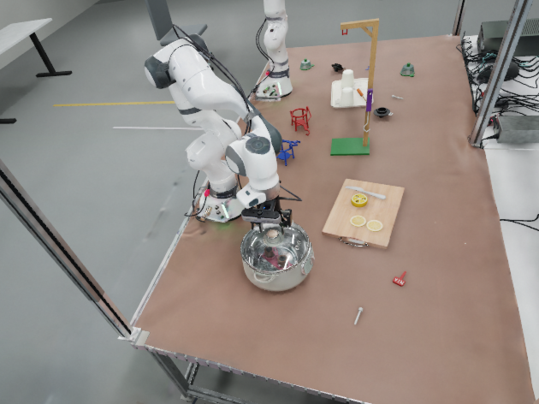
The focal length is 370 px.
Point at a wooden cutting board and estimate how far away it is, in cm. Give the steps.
Position in the image: (358, 234)
Edge pixels: (334, 203), (395, 221)
Apparent size = √((395 − 334)² + (221 − 203)²) = 64 px
Real size ≈ 24.3 cm
Depth = focal length × real size ÷ apparent size = 370 × 24.3 ÷ 64 = 140.5 cm
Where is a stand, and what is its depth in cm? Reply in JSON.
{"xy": [360, 147], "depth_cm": 174.4}
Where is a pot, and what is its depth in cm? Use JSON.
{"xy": [259, 280], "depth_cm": 121.3}
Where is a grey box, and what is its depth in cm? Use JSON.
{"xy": [531, 130], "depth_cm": 153.3}
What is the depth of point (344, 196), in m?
1.538
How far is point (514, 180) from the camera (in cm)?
145.4
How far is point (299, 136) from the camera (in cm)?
192.6
